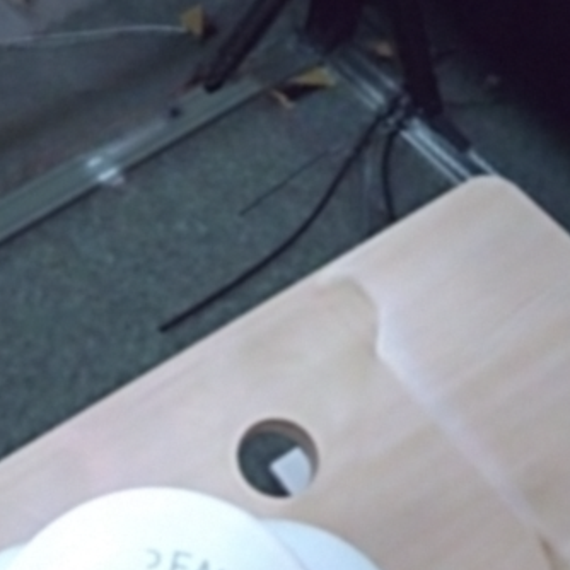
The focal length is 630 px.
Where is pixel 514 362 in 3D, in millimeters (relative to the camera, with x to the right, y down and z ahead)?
(140, 56, 434)

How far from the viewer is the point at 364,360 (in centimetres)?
41.8

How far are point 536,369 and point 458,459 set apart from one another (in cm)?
8.3

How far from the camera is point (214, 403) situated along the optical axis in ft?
1.263

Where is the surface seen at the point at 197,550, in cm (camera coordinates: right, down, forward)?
(-0.7, 2.2, 4.9)

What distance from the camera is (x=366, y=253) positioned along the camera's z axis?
0.461m

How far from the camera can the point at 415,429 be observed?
39.9cm

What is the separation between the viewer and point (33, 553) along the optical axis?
0.048 metres

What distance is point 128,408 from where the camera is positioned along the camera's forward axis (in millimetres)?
374

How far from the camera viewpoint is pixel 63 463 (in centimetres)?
34.8

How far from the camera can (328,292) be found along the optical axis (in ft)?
1.443

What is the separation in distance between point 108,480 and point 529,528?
0.245 m

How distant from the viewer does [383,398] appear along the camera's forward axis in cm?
40.6

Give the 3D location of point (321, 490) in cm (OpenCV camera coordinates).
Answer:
(2.0, 12.5, 36.8)
